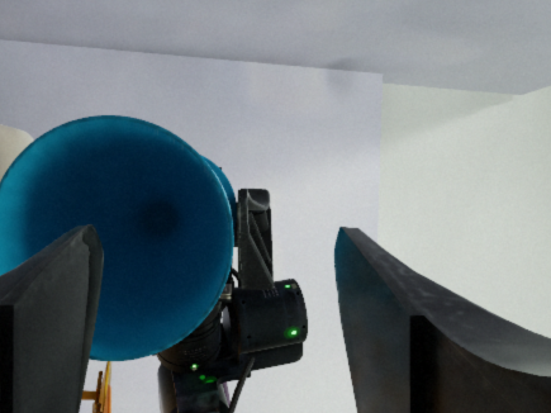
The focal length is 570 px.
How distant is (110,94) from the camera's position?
0.940 meters

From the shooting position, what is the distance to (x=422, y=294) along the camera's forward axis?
101 millimetres

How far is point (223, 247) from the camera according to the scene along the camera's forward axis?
0.798 feet

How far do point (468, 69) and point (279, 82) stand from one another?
1.143 feet

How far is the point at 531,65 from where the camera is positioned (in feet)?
3.452

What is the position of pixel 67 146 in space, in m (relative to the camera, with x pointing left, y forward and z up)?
(0.078, 0.210, 0.022)

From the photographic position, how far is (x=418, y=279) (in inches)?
4.29

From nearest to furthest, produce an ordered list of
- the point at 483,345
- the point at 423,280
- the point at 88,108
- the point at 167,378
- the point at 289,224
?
1. the point at 483,345
2. the point at 423,280
3. the point at 167,378
4. the point at 88,108
5. the point at 289,224

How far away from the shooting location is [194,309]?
0.705ft

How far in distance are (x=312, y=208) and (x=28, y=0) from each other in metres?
0.571

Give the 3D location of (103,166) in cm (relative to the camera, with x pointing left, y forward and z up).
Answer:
(7.8, 25.4, 1.8)

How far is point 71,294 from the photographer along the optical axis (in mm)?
125

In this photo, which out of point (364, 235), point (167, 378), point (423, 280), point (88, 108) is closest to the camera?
point (423, 280)

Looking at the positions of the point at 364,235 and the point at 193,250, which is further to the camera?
the point at 193,250

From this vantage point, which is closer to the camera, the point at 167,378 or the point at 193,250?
the point at 193,250

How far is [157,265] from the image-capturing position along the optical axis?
276 millimetres

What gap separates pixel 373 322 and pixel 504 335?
0.034 m

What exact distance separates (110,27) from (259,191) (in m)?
0.524

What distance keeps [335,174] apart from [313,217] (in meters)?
0.090

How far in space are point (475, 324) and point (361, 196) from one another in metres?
1.005

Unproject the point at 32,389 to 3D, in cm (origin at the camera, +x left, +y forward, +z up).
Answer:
(4.3, 9.9, -3.2)

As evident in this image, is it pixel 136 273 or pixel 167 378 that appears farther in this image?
pixel 167 378

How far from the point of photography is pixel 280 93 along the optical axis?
40.74 inches
